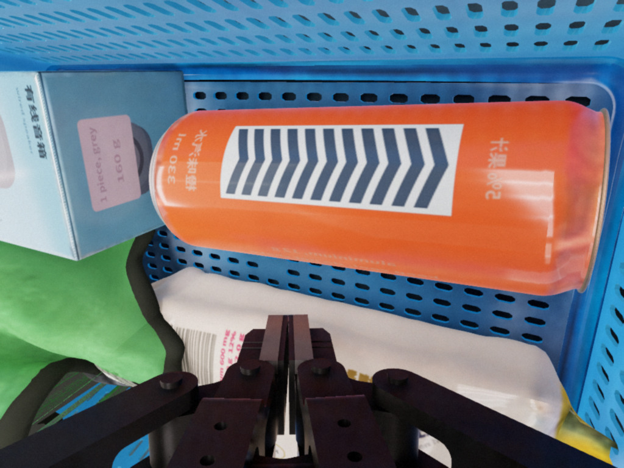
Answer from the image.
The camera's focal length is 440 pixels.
Operator: State the gripper-frame displacement from the fingertips to the orange drink can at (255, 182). [m] Digits only. Positive means right and down and forward.
Robot: [-0.010, -0.056, 0.005]
Operator: State the gripper-frame displacement from the fingertips to the surface at (134, 163). [m] Digits only. Positive means right and down and forward.
Robot: [-0.067, -0.061, 0.057]
Operator: State the gripper-frame displacement from the fingertips to the surface at (207, 188). [m] Digits only. Count right and down and forward as positive.
Robot: [-0.028, -0.053, 0.014]
Operator: State the gripper-frame displacement from the fingertips to the surface at (41, 158). [m] Digits only. Positive means right and down and forward.
Robot: [-0.091, -0.063, 0.030]
